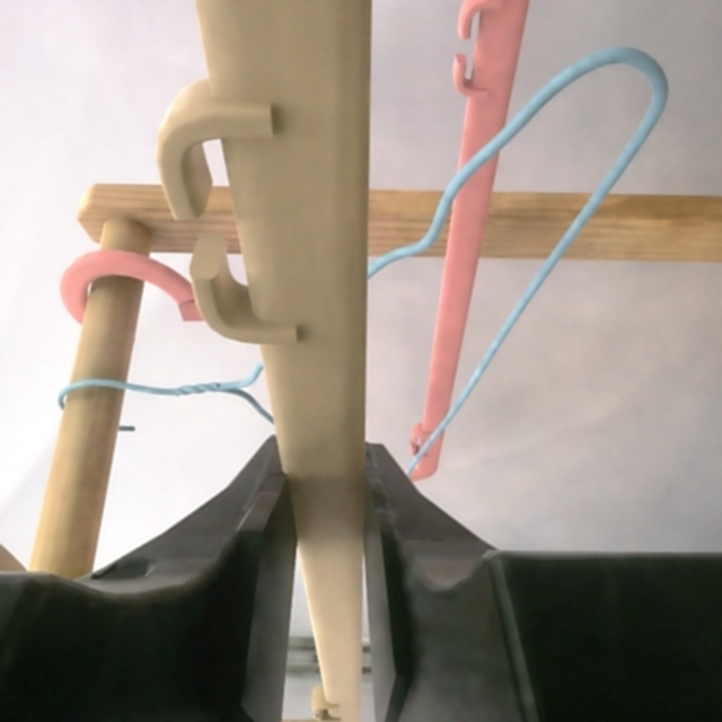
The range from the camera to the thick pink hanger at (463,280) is 0.306 meters.
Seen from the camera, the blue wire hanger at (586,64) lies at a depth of 0.132 meters.
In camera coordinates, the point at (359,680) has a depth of 0.242 meters.
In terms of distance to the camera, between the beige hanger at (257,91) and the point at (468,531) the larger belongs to the point at (468,531).
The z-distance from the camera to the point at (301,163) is 0.064 meters.
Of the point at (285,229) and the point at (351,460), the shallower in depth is the point at (285,229).
